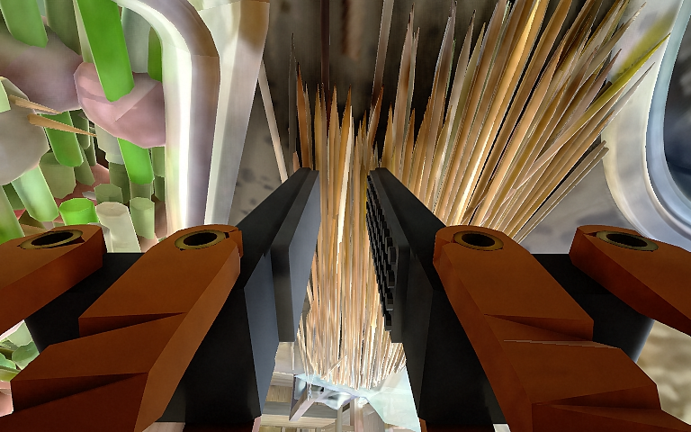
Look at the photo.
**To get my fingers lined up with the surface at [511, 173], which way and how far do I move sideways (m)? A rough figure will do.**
0.07m to the right

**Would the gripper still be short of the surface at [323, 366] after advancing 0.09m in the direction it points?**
yes

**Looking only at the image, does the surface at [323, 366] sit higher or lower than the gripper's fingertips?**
lower

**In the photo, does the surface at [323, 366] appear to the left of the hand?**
yes

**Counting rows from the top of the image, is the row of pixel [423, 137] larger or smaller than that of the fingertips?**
smaller

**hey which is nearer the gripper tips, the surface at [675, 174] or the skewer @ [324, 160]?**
the skewer @ [324, 160]

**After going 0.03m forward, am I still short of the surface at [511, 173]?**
no

